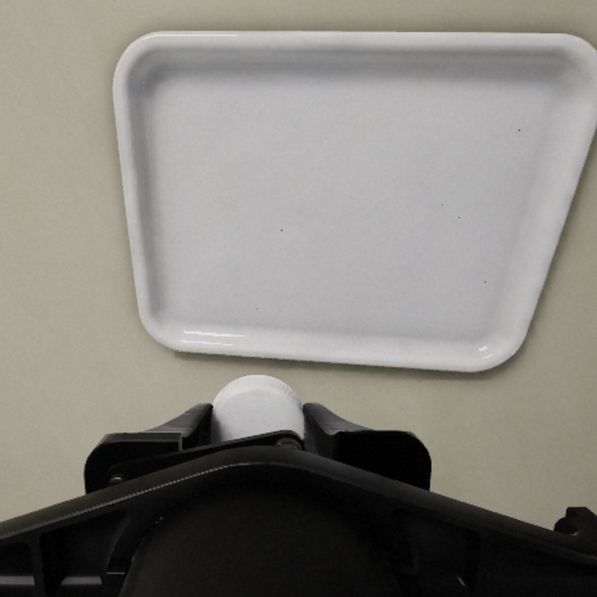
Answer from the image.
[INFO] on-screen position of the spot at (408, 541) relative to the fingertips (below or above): below
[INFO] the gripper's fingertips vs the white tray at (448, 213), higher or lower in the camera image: lower
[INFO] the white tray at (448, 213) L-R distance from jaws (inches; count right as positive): 5
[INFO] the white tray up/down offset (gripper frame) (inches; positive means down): -4
